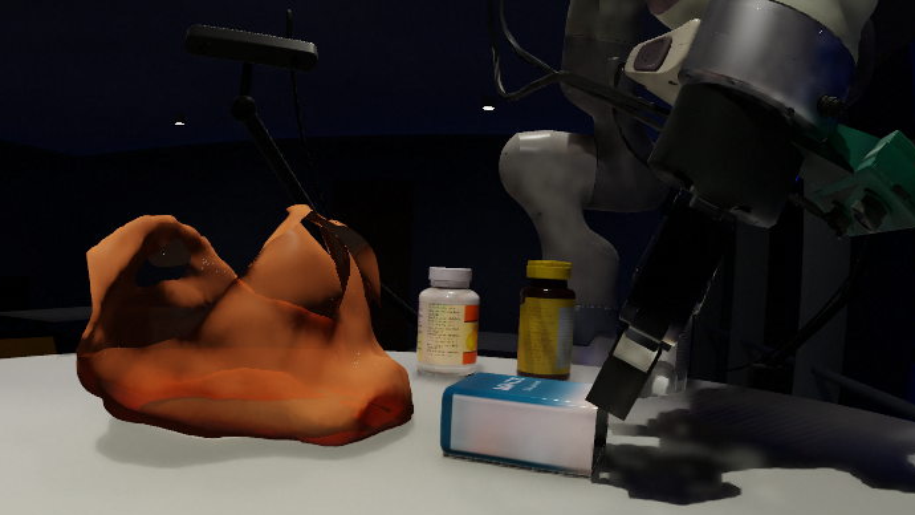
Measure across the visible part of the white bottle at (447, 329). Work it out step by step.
True size ≈ 7.9 cm
Edge pixels: (445, 375), (449, 286)
Apparent size = √((449 − 445)² + (375 − 286)²) = 89 px
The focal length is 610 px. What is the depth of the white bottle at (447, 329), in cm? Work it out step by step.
Distance from the camera = focal length × true size ÷ apparent size = 610 × 7.9 ÷ 89 = 54.1 cm
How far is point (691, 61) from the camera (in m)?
0.27
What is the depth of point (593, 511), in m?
0.25
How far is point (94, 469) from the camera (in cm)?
24.7
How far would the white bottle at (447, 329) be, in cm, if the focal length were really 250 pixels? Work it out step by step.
Distance from the camera = focal length × true size ÷ apparent size = 250 × 7.9 ÷ 89 = 22.2 cm
